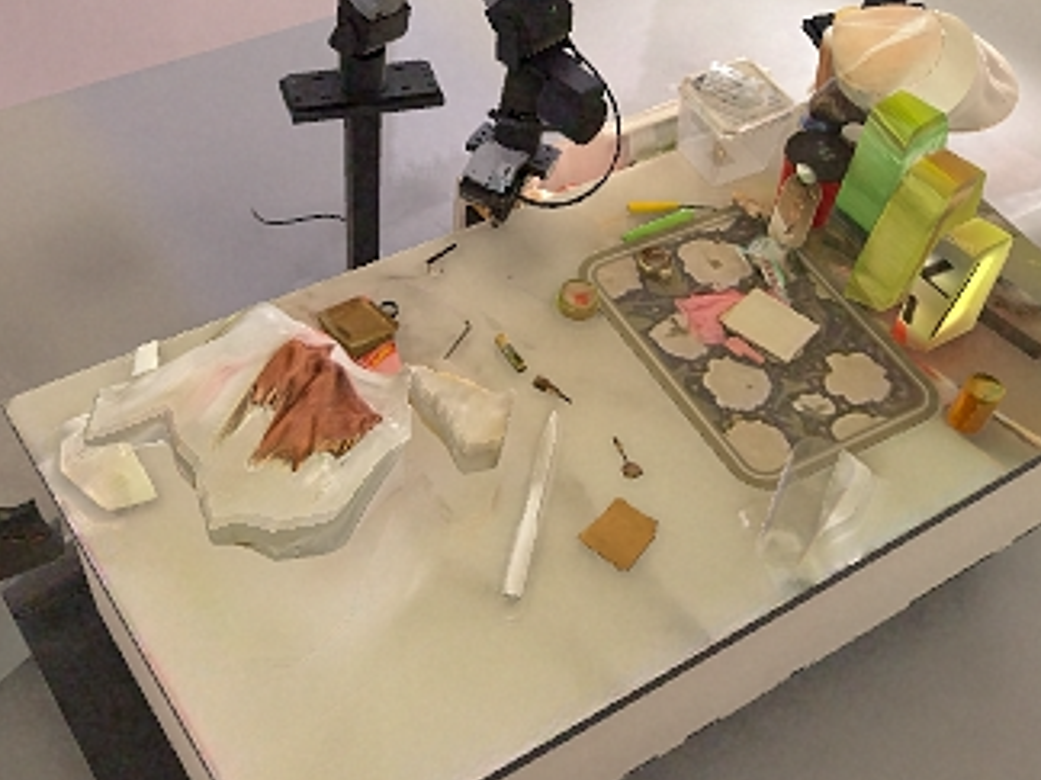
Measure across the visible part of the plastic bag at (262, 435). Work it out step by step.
True size: about 29.9 cm
Endpoints: (144, 372), (385, 501)
Apparent size = sqrt((385 - 144)^2 + (501 - 372)^2) = 273 px
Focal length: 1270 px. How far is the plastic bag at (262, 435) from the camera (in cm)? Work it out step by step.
Depth = focal length * true size / apparent size = 1270 * 29.9 / 273 = 139.1 cm
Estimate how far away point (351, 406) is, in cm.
136.0
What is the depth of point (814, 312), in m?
1.576
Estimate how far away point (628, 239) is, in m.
1.605
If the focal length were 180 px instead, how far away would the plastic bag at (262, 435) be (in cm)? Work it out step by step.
Depth = focal length * true size / apparent size = 180 * 29.9 / 273 = 19.7 cm
